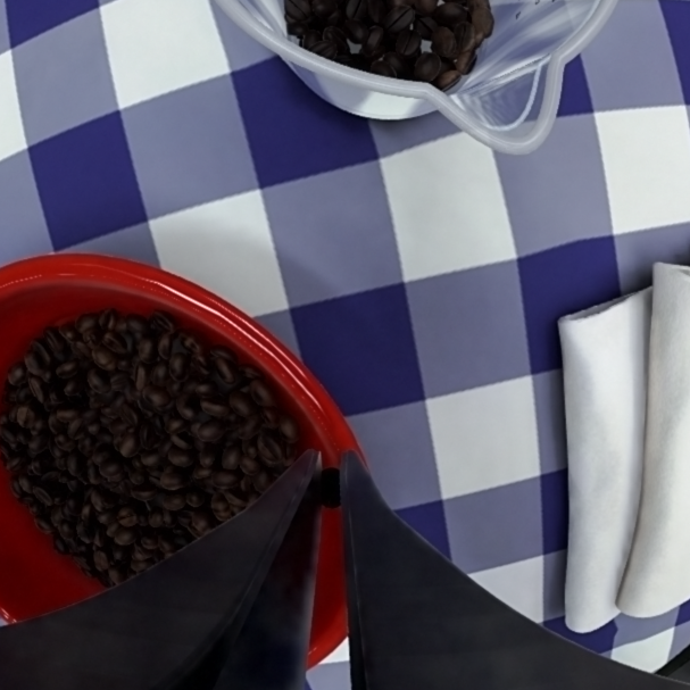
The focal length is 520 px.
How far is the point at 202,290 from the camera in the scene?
11.8 cm

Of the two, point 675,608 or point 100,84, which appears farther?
point 675,608

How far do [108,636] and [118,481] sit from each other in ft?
0.533

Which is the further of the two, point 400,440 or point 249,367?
point 400,440

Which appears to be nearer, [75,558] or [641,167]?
[641,167]

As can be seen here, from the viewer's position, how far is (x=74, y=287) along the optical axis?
0.416 ft

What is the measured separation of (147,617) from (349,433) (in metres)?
0.093

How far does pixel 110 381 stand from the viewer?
165 millimetres

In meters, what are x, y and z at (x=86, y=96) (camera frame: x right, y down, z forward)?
(-0.091, -0.088, 0.155)

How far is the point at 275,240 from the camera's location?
169 mm

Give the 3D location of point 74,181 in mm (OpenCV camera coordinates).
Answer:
(-96, -59, 164)

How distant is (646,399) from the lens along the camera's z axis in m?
0.161

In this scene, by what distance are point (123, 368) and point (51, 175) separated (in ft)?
0.251

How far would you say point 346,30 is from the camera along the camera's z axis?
131 mm

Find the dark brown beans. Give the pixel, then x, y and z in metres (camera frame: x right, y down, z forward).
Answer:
(165, 409), at (-0.060, 0.022, 0.168)

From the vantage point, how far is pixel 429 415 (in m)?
0.186

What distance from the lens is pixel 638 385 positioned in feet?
0.533

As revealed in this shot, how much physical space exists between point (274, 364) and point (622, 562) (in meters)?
0.166
